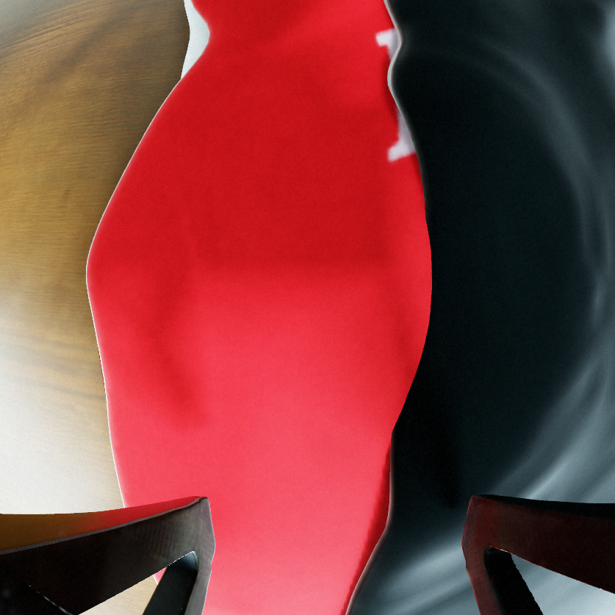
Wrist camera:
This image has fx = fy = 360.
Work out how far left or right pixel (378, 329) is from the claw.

10 millimeters to the right

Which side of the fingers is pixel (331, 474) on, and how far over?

2 millimeters to the left

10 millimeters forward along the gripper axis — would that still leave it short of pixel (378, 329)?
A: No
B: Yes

B

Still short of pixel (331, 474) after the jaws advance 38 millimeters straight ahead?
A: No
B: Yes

A

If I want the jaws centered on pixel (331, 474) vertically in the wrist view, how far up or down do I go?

3 millimeters up

